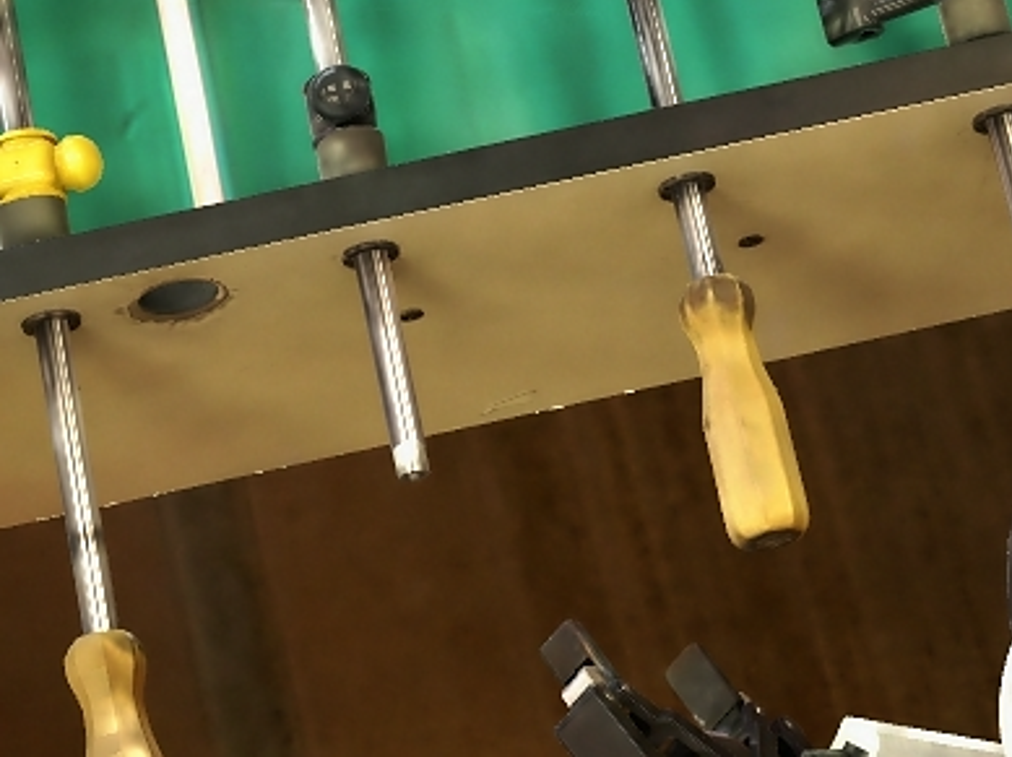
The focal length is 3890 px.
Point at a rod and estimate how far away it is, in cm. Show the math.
Location: (779, 495)
Edge pixels: (683, 182), (775, 548)
Span in pixels = √((775 - 683)² + (548 - 182)²) = 377 px
True span ≈ 18.0 cm
Distance from the camera = focal length × true span / span in pixels = 3890 × 18.0 / 377 = 185.7 cm
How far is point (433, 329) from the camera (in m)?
1.896
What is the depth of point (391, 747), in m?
2.553
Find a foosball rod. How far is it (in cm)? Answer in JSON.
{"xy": [115, 727], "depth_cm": 169.9}
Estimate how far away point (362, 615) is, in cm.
258.8
